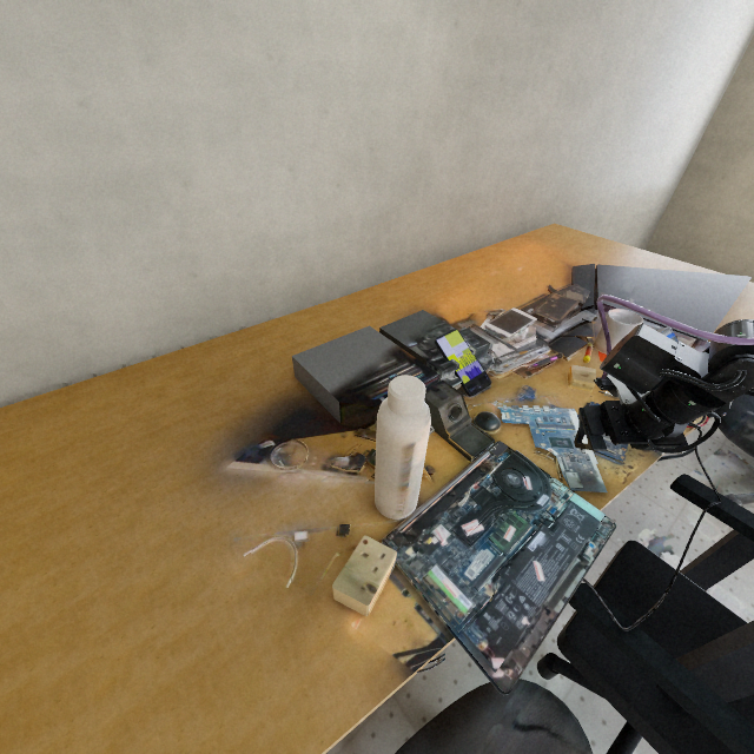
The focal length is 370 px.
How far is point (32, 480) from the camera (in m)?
0.632
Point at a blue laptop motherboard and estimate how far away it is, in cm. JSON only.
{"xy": [548, 424], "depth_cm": 76.8}
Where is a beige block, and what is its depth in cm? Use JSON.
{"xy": [375, 557], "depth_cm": 51.5}
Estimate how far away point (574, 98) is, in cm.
147.6
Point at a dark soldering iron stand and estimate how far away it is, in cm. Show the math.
Pixel: (451, 422)
Edge pixels: (430, 386), (478, 455)
Apparent size = sqrt((478 - 430)**2 + (455 - 386)**2) = 84 px
Physical size ~ 16.8 cm
Depth = focal length * physical size / apparent size = 370 * 16.8 / 84 = 74.0 cm
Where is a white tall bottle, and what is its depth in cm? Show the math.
Pixel: (398, 461)
Edge pixels: (375, 457), (423, 462)
Apparent size = sqrt((423 - 375)**2 + (462 - 457)**2) = 48 px
Physical size ~ 6.9 cm
Depth = focal length * physical size / apparent size = 370 * 6.9 / 48 = 53.2 cm
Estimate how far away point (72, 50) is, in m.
0.595
